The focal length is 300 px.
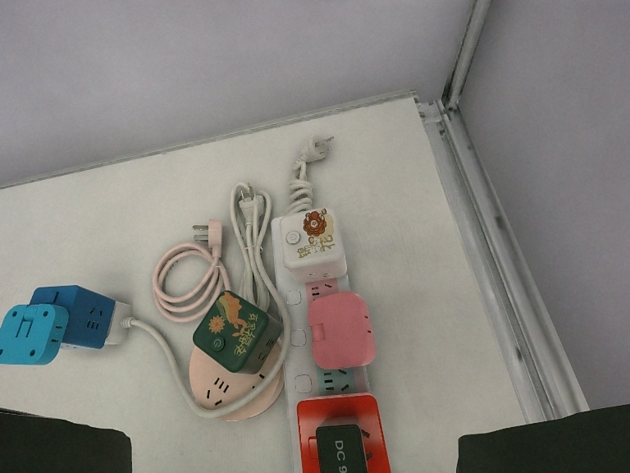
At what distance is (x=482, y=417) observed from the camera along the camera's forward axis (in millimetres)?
291

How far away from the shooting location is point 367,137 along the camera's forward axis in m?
0.44

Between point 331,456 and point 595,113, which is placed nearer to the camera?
point 331,456

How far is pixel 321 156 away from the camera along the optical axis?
1.385 feet

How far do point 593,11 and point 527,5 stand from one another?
3.46 inches

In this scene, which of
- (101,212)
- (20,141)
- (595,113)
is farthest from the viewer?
(20,141)

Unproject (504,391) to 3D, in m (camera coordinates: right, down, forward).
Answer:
(0.168, 0.140, 0.298)

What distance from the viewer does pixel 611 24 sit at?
24.6cm

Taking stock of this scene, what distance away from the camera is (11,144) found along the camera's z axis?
1.615 ft

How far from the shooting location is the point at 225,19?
373 millimetres

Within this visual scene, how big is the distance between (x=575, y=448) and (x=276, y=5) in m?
0.46

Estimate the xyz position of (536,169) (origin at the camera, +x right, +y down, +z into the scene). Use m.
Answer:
(0.229, -0.070, 0.352)

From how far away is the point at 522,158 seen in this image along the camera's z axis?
37.3 cm

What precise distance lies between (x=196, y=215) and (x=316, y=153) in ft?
0.63

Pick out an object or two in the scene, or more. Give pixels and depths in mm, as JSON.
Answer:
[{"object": "light blue flat plug", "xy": [34, 346], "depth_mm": 256}, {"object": "white socket", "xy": [117, 318], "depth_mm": 348}, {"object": "pink plug", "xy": [344, 337], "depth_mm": 276}, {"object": "white plug cube", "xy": [315, 260], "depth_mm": 279}, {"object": "dark green plug cube", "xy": [237, 332], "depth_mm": 259}]

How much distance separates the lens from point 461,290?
13.36 inches

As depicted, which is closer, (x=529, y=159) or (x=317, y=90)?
(x=529, y=159)

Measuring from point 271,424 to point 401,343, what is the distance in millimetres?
156
